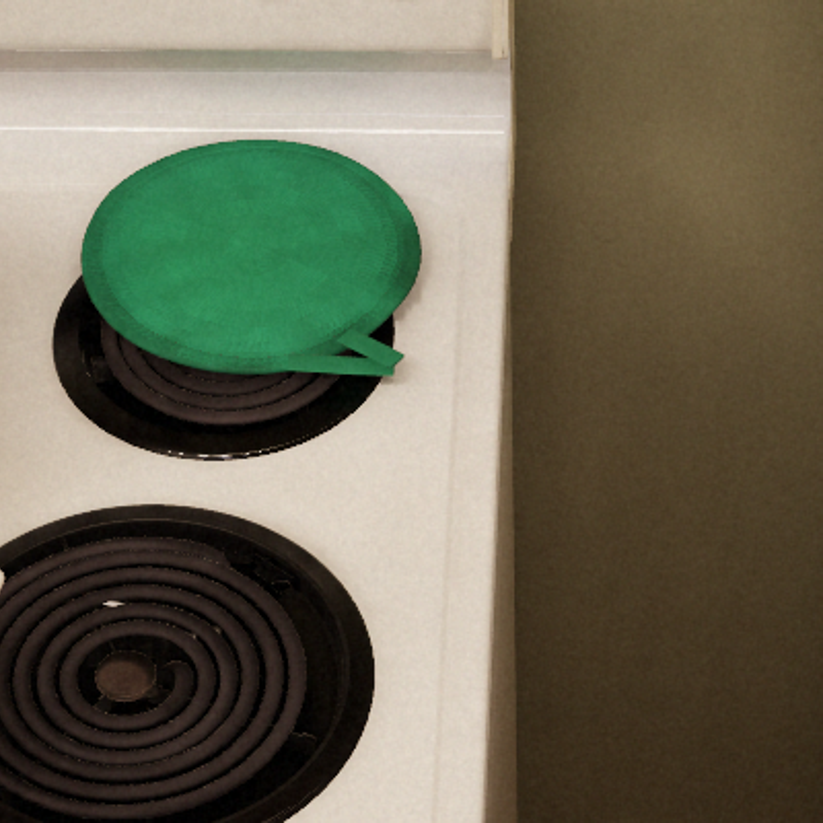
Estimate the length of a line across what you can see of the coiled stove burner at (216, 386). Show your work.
Actual span ≈ 12.7 cm
Endpoints: (93, 358), (308, 408)
Apparent span = √((308 − 93)² + (408 − 358)²) = 221 px
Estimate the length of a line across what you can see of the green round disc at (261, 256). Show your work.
Actual span ≈ 19.4 cm
Endpoints: (80, 254), (421, 259)
Apparent span = √((421 − 80)² + (259 − 254)²) = 341 px
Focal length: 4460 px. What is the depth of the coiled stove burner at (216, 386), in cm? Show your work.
Distance from the camera = focal length × actual span / apparent span = 4460 × 12.7 / 221 = 256.3 cm
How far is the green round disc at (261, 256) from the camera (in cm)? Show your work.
Distance from the camera = focal length × actual span / apparent span = 4460 × 19.4 / 341 = 253.7 cm
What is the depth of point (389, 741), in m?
2.31
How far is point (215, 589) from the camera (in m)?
2.38
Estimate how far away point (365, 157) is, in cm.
260.9
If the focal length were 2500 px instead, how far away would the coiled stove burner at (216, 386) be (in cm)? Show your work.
Distance from the camera = focal length × actual span / apparent span = 2500 × 12.7 / 221 = 143.7 cm
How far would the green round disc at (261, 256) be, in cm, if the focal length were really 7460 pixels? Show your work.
Distance from the camera = focal length × actual span / apparent span = 7460 × 19.4 / 341 = 424.4 cm
